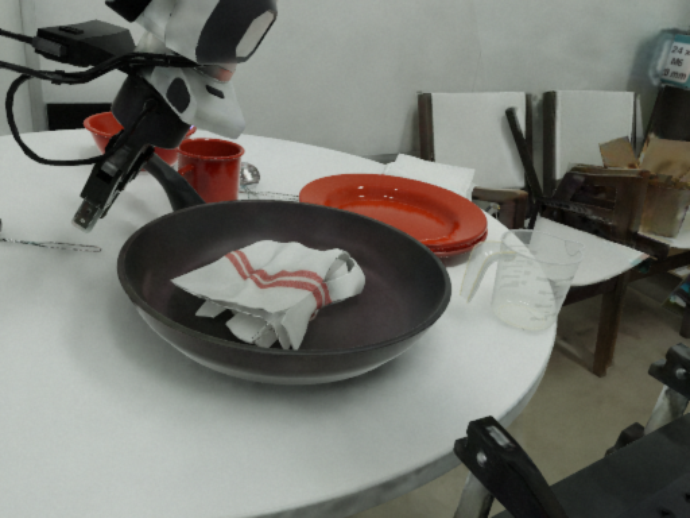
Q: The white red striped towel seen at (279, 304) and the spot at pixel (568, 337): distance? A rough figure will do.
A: 175 centimetres or so.
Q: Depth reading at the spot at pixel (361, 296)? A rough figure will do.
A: The depth is 63 centimetres.
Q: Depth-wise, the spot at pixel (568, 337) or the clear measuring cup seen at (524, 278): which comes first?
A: The clear measuring cup seen at (524, 278) is in front.
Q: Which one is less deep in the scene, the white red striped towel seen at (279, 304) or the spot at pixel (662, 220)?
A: The nearer one is the white red striped towel seen at (279, 304).
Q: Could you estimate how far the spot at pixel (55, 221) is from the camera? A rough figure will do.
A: It's about 72 centimetres away.
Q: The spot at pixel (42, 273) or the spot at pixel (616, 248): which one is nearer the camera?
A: The spot at pixel (42, 273) is the nearer one.
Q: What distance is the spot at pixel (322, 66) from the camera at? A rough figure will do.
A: Approximately 151 centimetres.
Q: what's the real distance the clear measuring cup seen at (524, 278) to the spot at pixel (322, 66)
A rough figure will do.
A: They're about 108 centimetres apart.
